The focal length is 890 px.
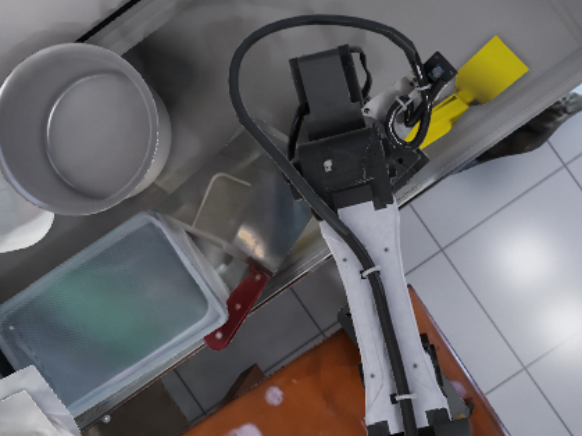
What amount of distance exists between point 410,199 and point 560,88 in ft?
0.724

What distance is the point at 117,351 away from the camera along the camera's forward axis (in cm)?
100.9

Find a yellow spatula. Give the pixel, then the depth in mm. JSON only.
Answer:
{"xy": [485, 72], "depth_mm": 1053}

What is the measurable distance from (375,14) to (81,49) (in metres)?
0.349

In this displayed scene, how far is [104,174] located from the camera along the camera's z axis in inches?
43.50

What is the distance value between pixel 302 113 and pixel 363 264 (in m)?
0.158

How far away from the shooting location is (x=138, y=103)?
1.097 metres

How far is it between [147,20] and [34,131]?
0.633 feet

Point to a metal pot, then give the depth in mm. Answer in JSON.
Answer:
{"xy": [99, 113], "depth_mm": 1102}

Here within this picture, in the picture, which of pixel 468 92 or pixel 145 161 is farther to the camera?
pixel 468 92

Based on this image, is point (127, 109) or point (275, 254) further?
point (127, 109)

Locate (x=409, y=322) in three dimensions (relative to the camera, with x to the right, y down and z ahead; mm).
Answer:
(90, 80, 675)

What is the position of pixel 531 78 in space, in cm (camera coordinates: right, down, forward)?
(28.7, -16.7, 105.3)

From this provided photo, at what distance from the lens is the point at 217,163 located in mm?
1033

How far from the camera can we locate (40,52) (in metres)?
0.983

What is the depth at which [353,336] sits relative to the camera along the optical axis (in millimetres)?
1106

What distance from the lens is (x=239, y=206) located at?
1033 mm

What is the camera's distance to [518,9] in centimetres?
105.1

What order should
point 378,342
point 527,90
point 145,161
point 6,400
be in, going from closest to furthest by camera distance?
point 378,342 → point 6,400 → point 145,161 → point 527,90
